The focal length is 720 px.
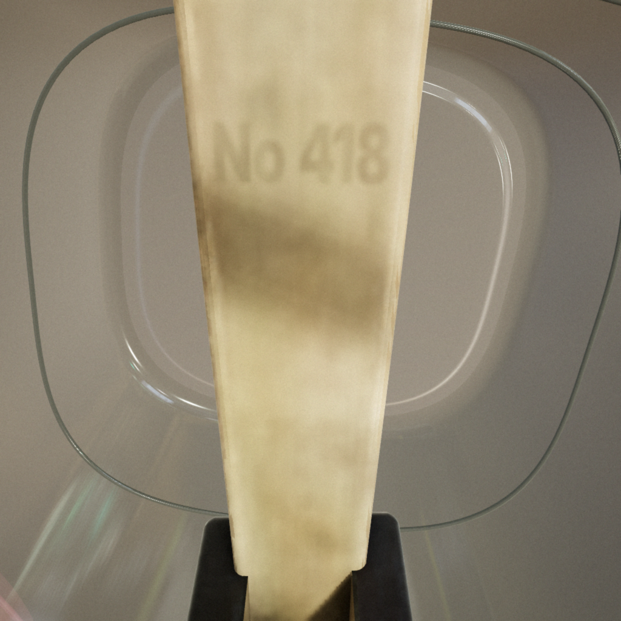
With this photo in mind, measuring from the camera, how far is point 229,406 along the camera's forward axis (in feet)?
0.245

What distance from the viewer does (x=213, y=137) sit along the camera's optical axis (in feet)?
0.202

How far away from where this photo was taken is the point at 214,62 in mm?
59

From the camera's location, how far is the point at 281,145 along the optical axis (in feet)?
0.203

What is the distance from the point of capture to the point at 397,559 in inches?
3.48

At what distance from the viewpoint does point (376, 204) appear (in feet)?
0.211

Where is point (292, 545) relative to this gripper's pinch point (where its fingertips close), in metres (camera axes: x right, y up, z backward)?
(-0.001, 0.008, 0.017)

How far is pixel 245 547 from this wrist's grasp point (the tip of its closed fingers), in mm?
20

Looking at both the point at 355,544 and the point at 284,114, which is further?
the point at 355,544

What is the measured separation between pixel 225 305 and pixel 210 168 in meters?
0.014

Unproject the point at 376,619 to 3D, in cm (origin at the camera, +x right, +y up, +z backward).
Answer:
(0.7, -3.5, -8.1)

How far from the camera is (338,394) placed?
7.4 centimetres

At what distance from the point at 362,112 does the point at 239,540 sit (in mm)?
51

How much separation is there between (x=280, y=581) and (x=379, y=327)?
0.122ft

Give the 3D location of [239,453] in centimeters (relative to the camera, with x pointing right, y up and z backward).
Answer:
(-0.8, -1.5, -7.8)

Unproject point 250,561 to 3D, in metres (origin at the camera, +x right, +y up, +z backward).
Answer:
(-0.007, -0.030, -0.086)

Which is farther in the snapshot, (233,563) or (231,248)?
(233,563)

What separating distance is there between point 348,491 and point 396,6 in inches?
1.98

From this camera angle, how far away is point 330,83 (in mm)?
59

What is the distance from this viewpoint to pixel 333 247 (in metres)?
0.066

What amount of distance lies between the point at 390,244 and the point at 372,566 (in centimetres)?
4.3

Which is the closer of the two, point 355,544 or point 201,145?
point 201,145
